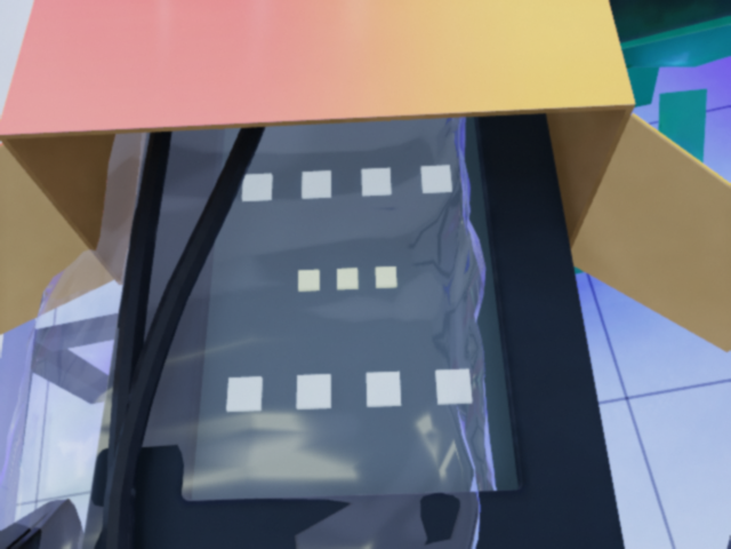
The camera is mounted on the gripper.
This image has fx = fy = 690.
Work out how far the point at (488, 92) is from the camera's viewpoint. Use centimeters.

8.1 cm

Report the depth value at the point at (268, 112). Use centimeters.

8.1 cm

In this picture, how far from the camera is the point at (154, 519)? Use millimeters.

88 mm

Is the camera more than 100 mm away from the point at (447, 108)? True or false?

False

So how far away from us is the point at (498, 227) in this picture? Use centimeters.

10.5 cm

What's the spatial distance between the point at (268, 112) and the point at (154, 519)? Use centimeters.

5.3 cm

